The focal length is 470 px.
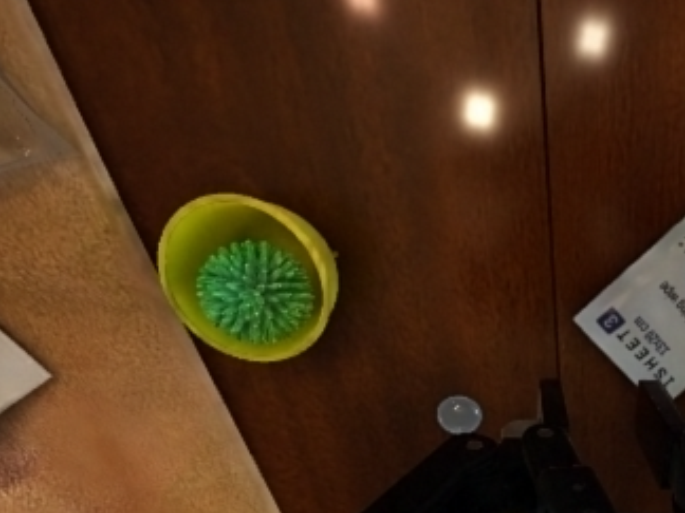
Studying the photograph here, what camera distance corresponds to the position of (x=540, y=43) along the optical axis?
18.2 centimetres

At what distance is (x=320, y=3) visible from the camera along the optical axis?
0.207 m

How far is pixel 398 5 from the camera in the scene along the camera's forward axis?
198 millimetres

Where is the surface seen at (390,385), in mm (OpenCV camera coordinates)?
(24, 63, 226)

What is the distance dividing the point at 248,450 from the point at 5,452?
0.365 ft

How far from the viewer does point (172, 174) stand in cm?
23.8

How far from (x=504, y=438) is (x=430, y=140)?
124mm

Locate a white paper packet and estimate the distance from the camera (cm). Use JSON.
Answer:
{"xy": [652, 345], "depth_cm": 17.5}

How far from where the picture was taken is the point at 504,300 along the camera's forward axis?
0.658 feet

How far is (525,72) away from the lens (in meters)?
0.185

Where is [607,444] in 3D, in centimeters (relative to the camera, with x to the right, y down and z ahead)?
(12.8, 9.1, 19.3)

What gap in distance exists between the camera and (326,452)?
0.244m

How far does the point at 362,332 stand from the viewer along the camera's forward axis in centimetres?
22.5

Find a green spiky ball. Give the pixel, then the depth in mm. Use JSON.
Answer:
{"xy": [252, 288], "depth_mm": 203}
